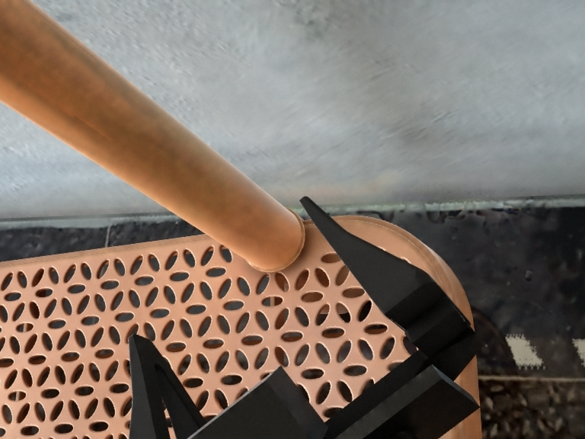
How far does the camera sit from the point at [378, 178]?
0.622m.

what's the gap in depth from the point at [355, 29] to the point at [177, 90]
0.088m.

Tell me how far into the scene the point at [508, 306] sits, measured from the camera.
0.605m.

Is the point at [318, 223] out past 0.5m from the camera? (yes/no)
No.

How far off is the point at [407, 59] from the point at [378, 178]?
0.178m.

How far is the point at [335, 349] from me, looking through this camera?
0.505m.

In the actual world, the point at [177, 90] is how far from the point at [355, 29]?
0.136m.

